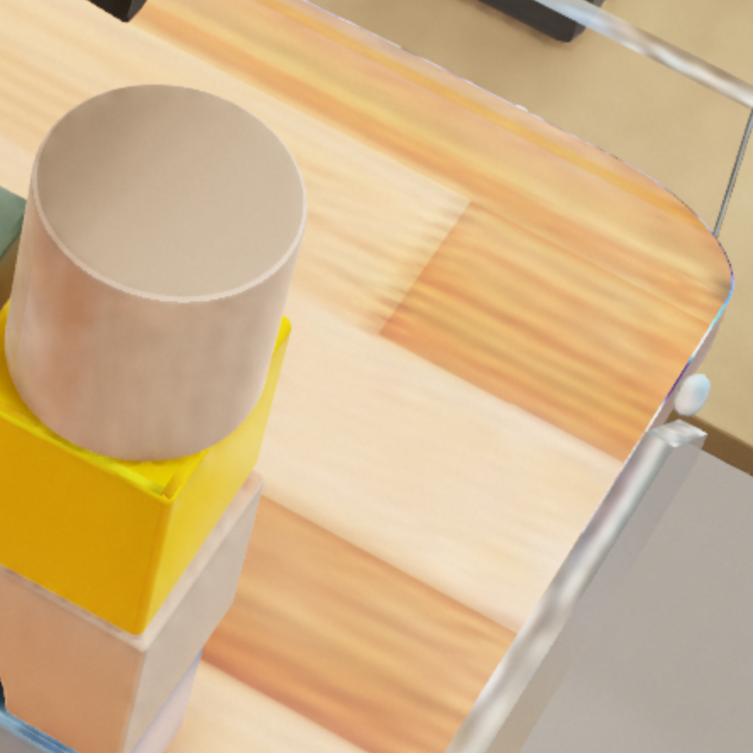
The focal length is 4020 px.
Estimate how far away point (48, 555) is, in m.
0.451
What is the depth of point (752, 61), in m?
1.092
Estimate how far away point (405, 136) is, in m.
0.581
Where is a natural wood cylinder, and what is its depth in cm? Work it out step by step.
Location: (188, 208)
Edge pixels: (124, 459), (187, 88)
Apparent size = √((187 - 124)² + (459 - 88)²) = 376 px
Physical size ≈ 4.1 cm
Depth = focal length · physical size / apparent size = 4020 · 4.1 / 376 = 43.8 cm
